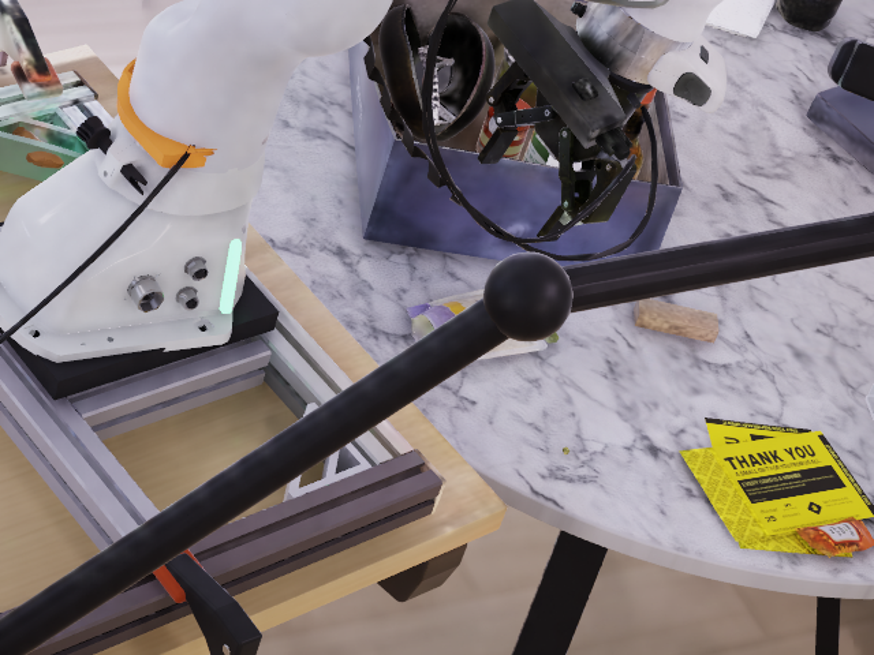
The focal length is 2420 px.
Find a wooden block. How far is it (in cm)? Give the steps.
Location: (671, 315)
Edge pixels: (633, 310), (718, 329)
Size in the image = √((718 - 633)² + (329 - 310)²) = 87 px
Physical size ≈ 7.8 cm
Depth = focal length × physical size / size in the image = 2420 × 7.8 / 87 = 217.0 cm
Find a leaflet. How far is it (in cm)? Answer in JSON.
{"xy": [725, 429], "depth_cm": 210.2}
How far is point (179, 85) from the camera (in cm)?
172.9
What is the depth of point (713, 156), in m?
2.408
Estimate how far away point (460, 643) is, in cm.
285.8
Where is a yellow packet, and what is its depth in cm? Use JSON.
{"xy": [758, 481], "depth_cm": 205.8}
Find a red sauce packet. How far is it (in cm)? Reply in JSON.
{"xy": [836, 543], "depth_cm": 201.4}
